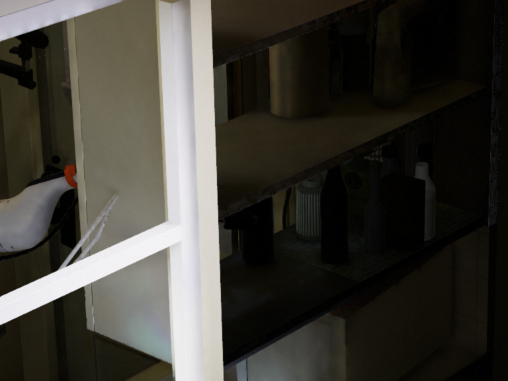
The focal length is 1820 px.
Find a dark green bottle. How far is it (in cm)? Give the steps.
Pixel: (338, 201)
Opposite edges: (320, 213), (348, 213)
Size in pixels = 348 - 320 = 28 px
Actual size ~ 5.8 cm
Distance = focal length * actual size / size in pixels = 1820 * 5.8 / 28 = 377.0 cm
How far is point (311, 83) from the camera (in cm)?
367.5
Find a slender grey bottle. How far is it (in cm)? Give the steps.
Pixel: (373, 234)
Opposite edges: (375, 160), (375, 251)
Size in pixels = 251 - 160 = 91 px
Actual size ~ 19.9 cm
Distance = focal length * actual size / size in pixels = 1820 * 19.9 / 91 = 398.0 cm
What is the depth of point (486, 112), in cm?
387.5
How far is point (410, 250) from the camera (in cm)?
380.1
